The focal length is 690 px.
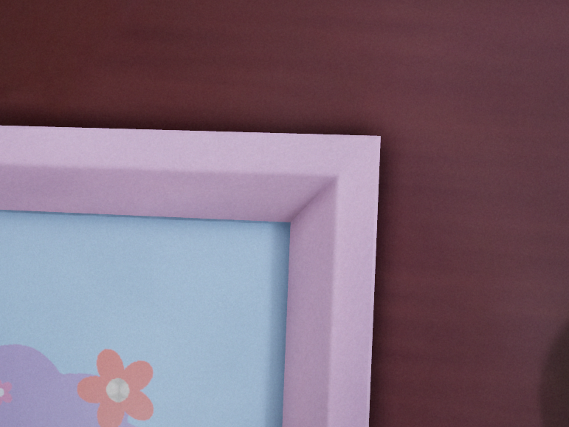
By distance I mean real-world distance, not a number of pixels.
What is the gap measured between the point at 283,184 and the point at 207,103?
25 mm

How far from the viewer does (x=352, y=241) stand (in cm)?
10.7

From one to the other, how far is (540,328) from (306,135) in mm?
52

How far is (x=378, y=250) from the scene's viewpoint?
121mm

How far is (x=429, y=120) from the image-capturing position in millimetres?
120

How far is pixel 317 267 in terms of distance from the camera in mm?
110

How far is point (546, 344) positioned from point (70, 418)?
0.084 m

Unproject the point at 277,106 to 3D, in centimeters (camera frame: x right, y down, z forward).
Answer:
(-0.1, -1.9, 12.2)

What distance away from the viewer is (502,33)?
11.9 cm

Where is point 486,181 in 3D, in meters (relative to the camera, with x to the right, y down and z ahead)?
(0.035, -0.006, 0.119)

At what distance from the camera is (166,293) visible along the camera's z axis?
0.393 feet

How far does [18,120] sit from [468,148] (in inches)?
3.23

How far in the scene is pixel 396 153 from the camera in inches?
4.74

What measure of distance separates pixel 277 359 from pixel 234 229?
24 mm

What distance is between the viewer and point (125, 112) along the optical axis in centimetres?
12.5

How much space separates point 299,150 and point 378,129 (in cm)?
2.0

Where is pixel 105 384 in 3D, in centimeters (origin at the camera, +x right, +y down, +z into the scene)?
(-3.2, 3.0, 12.1)

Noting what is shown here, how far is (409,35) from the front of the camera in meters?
0.120
